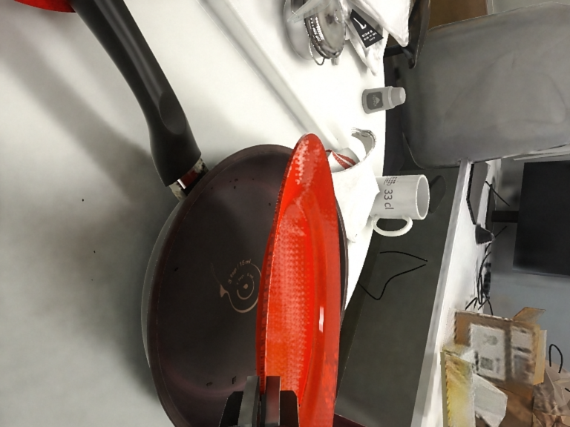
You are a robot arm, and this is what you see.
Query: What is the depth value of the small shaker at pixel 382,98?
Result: 63.5 centimetres
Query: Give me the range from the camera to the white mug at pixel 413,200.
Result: 61.8 centimetres
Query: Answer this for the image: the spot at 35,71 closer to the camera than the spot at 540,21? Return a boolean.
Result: true
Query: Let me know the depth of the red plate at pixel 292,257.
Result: 25.7 centimetres
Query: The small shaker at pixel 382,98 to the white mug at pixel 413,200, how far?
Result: 19.1 centimetres
